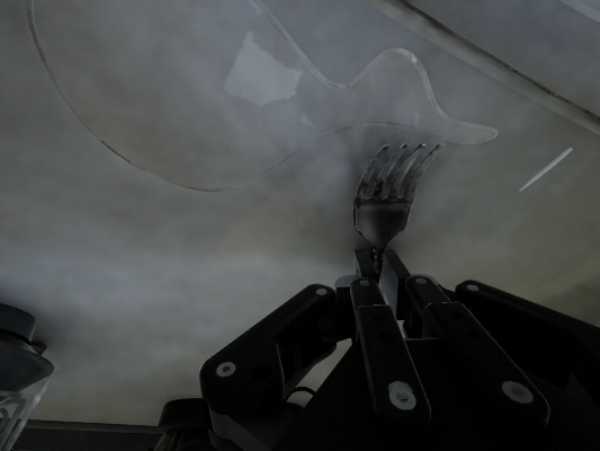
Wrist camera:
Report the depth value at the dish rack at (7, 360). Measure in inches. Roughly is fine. The dish rack at (7, 360) sits about 10 inches away.
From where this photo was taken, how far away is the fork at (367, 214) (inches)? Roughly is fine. Close to 5 inches.
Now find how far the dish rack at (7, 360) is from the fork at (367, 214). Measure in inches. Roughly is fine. Approximately 12 inches.
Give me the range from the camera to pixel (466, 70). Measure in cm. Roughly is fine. I'd say 9 centimeters.
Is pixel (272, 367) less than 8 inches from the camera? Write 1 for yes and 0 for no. 1
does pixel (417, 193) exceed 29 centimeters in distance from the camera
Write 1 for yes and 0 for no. 0
